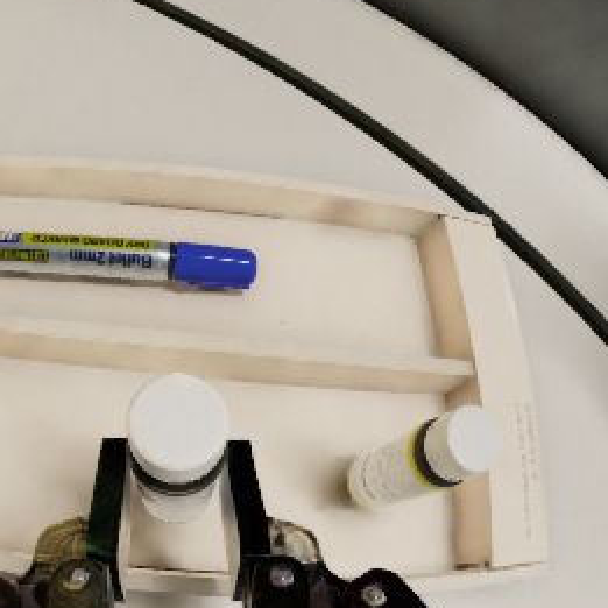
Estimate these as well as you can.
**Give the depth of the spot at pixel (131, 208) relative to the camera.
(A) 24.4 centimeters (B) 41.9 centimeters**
A

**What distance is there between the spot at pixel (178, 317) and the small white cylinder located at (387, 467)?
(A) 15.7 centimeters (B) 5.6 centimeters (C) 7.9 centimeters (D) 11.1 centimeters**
D

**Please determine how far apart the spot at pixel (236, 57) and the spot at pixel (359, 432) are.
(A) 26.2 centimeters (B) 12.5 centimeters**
A

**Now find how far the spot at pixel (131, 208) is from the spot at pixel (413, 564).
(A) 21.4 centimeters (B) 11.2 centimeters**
A

